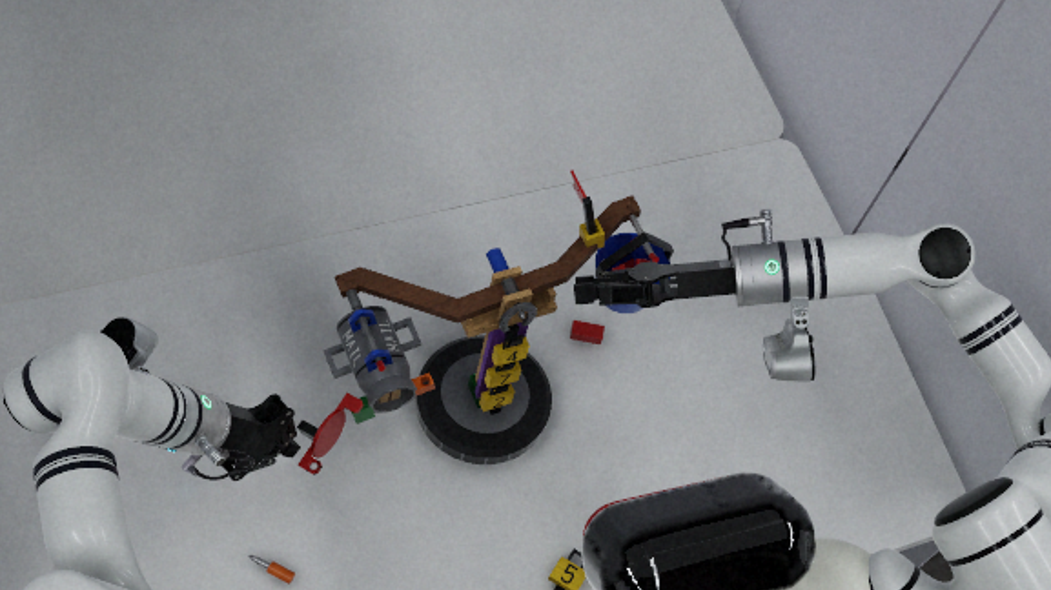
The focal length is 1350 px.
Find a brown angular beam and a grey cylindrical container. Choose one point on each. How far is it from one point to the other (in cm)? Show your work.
Brown angular beam: at (614, 221), depth ~ 140.8 cm
Grey cylindrical container: at (383, 339), depth ~ 137.8 cm
Offset across the image ~ 26.7 cm
Depth offset = 140.8 - 137.8 = 3.0 cm
Distance = sqrt(offset across the image**2 + depth offset**2) = sqrt(26.7**2 + 3.0**2) = 26.9 cm
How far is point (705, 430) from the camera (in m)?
1.65
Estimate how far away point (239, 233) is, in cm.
165.9
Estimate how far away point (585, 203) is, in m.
1.34
